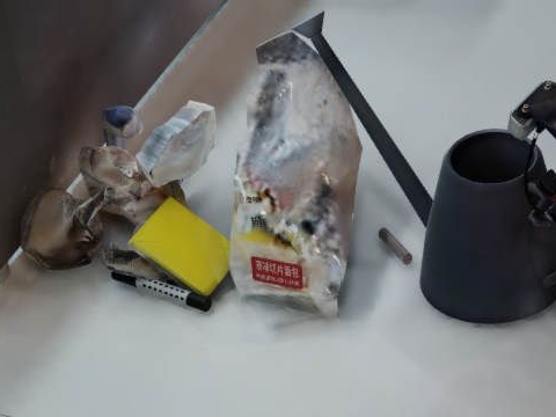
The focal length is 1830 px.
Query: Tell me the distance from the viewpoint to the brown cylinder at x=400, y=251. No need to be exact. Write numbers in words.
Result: Seven feet
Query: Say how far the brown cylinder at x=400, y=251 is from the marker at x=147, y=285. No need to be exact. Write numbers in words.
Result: One foot
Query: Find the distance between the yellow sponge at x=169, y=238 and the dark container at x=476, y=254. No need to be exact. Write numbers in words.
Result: One foot
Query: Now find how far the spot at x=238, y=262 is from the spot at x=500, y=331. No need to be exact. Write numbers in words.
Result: One foot
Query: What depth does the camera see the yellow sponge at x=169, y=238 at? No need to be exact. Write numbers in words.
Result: Seven feet
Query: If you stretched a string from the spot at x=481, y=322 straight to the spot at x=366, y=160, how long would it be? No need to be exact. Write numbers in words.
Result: One foot
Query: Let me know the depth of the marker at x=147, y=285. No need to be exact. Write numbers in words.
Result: Seven feet
